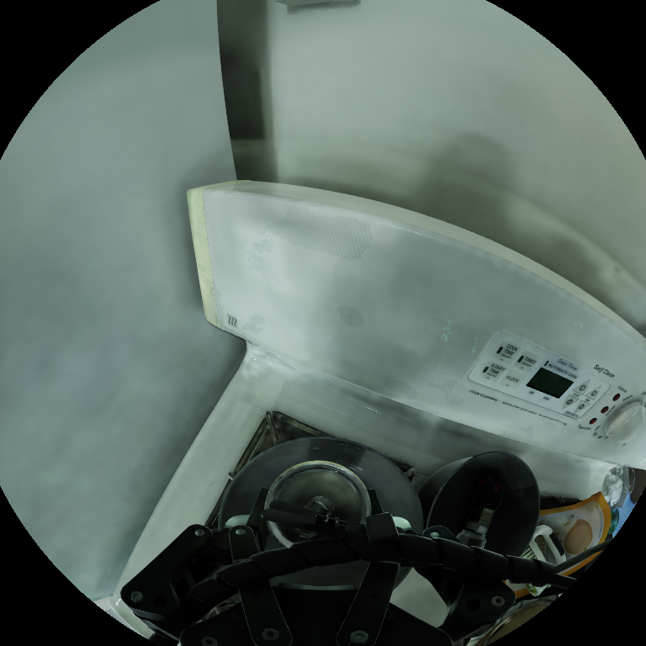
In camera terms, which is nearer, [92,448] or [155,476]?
[92,448]

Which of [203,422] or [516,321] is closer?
[516,321]

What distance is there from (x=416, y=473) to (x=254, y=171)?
20.66 inches

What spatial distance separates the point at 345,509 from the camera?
10.1 centimetres

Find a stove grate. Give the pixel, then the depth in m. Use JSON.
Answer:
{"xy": [269, 419], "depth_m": 0.289}

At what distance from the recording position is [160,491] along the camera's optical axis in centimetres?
27.4

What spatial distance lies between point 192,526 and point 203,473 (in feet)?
0.807

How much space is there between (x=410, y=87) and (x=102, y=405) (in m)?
0.474

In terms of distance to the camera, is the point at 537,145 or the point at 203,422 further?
the point at 203,422

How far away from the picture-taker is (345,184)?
0.324 meters

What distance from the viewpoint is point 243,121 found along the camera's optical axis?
0.284 meters

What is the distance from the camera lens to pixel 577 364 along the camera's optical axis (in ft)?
0.380

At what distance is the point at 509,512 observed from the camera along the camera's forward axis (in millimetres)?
205

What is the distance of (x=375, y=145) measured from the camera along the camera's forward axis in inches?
10.22

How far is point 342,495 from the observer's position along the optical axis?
105 mm

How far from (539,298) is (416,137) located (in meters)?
0.242

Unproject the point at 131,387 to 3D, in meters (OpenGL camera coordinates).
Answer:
(-0.203, -0.068, -0.205)

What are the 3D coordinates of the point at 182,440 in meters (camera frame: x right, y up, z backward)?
(-0.217, -0.181, -0.313)
